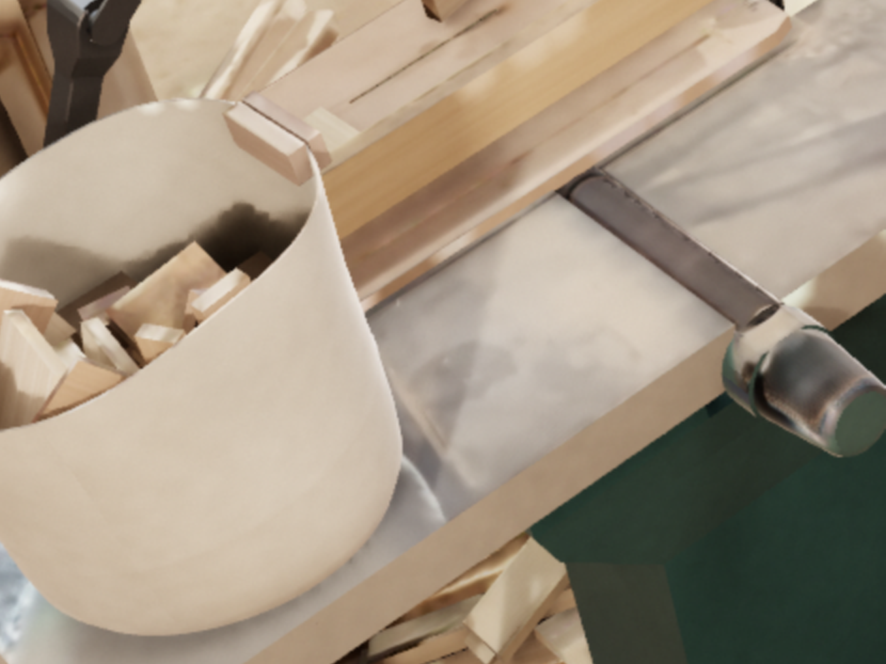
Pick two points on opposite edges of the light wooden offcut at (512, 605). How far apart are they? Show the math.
Actual size ≈ 7.2 cm
Edges: (489, 587), (536, 624)
Size in pixels = √((536 − 489)² + (624 − 587)²) = 60 px
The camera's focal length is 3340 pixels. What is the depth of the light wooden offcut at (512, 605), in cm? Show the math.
Depth = focal length × actual size ÷ size in pixels = 3340 × 7.2 ÷ 60 = 400.8 cm
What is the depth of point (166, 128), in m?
3.03
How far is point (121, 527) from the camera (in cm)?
286.5
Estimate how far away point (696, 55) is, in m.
3.42
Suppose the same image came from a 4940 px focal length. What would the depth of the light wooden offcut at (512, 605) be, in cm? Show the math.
Depth = focal length × actual size ÷ size in pixels = 4940 × 7.2 ÷ 60 = 592.8 cm
